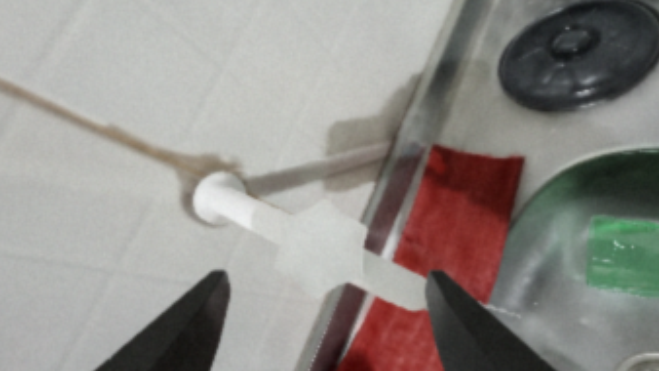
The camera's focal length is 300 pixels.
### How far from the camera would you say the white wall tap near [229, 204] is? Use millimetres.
190 millimetres.

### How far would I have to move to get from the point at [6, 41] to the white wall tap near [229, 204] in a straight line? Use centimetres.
12.1 centimetres.

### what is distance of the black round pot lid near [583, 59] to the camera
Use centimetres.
30.6 centimetres.

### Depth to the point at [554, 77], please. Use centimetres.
32.0 centimetres.

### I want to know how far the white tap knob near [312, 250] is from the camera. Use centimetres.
8.7 centimetres.

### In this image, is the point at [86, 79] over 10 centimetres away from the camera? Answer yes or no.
Yes.

